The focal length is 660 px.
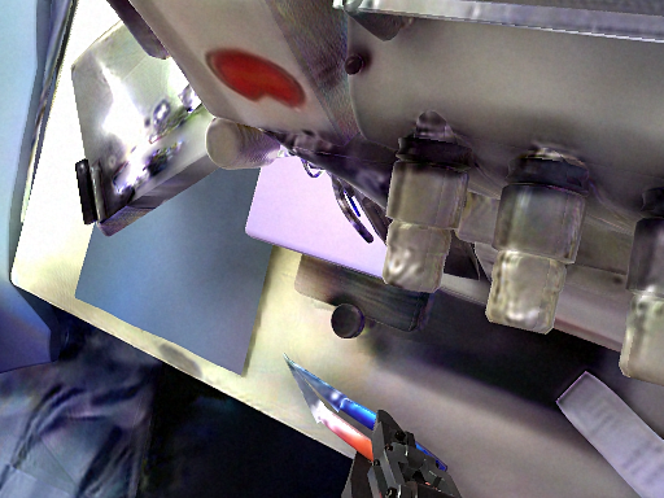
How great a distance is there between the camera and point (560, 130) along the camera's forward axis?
171mm

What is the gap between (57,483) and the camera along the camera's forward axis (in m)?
0.825

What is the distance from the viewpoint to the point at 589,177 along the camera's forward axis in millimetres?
175

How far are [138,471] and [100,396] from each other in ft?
0.342

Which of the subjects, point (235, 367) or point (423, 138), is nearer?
point (423, 138)

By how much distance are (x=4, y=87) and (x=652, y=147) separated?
0.624 m

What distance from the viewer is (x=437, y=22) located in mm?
180

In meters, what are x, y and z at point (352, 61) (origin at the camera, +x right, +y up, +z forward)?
(0.006, 0.056, 0.198)

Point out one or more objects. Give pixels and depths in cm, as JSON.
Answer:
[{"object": "pale lavender strip", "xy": [642, 445], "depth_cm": 33.2}, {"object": "thread snips", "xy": [301, 376], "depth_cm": 42.3}]

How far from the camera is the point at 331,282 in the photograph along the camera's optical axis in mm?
426

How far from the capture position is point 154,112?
409 mm

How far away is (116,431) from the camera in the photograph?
2.550 ft

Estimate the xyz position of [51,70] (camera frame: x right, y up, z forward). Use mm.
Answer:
(-269, 171, 633)

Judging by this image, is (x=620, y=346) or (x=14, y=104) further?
(x=14, y=104)

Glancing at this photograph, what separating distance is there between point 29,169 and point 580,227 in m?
0.595

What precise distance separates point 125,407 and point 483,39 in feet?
2.320

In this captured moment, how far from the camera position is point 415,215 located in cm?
18.9

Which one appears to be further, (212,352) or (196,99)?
(212,352)
